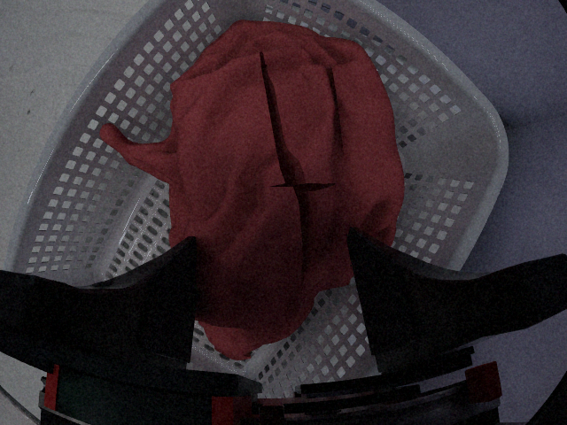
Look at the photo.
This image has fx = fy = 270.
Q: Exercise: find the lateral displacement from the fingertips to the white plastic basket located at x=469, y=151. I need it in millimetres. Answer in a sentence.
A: That's 146 millimetres right.
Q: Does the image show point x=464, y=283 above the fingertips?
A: No.
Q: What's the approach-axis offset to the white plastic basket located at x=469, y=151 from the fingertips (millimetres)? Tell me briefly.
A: 51 millimetres from the fingertips.
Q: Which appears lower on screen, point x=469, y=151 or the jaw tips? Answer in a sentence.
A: The jaw tips are lower in the camera image.
